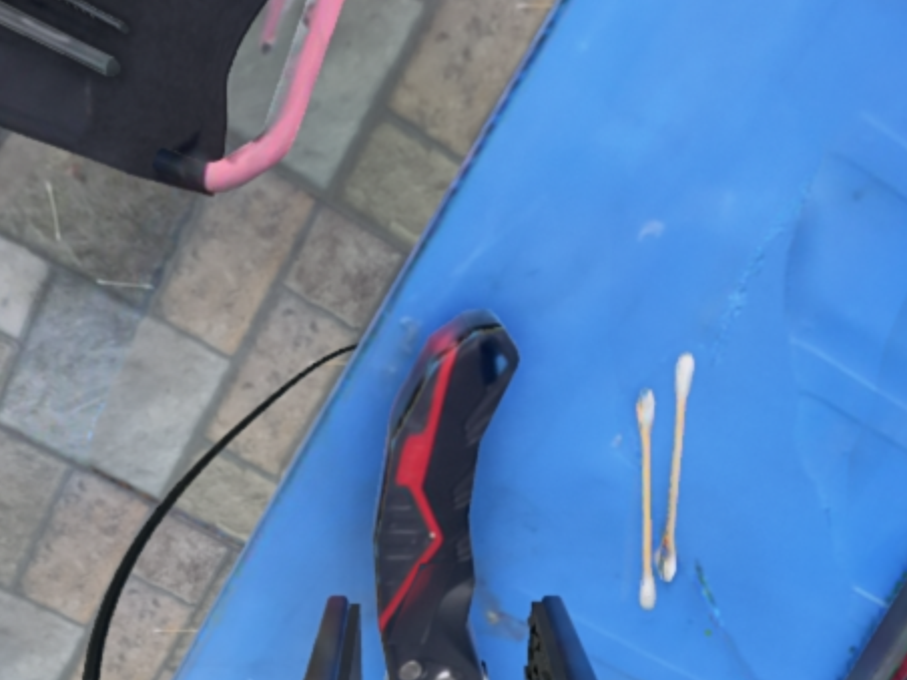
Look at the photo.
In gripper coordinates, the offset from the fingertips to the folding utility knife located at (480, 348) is 9 millimeters right, 55 millimeters up and 27 millimeters forward.
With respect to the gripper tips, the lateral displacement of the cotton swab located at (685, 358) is 66 millimeters right.
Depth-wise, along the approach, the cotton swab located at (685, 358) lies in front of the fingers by 46 millimeters.
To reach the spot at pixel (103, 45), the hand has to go left.
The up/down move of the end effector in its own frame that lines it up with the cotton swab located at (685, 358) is 47 millimeters up.
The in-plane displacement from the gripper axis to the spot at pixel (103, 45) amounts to 194 millimeters left and 179 millimeters up.
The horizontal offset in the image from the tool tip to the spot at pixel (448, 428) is 2 millimeters right.
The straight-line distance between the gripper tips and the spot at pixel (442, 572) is 27 millimeters.
